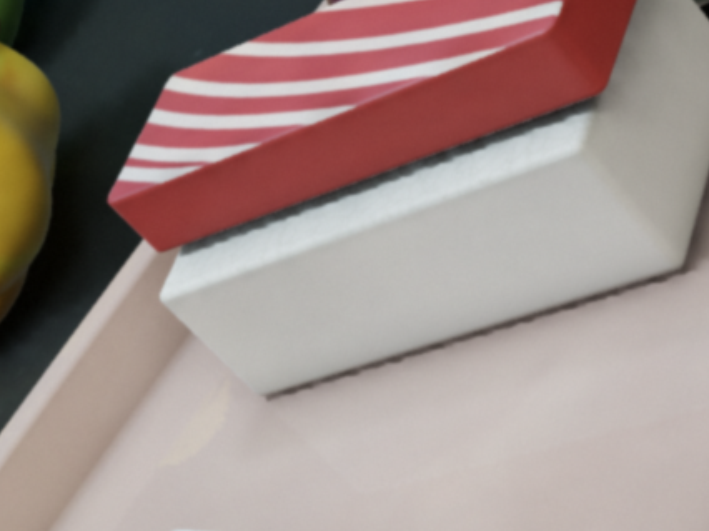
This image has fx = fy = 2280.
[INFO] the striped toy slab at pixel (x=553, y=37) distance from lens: 10 in
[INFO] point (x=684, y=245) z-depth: 11 in
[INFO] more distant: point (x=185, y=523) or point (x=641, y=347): Point (x=185, y=523)
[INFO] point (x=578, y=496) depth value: 10 in
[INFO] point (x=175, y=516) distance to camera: 12 in
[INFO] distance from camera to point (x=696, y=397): 10 in
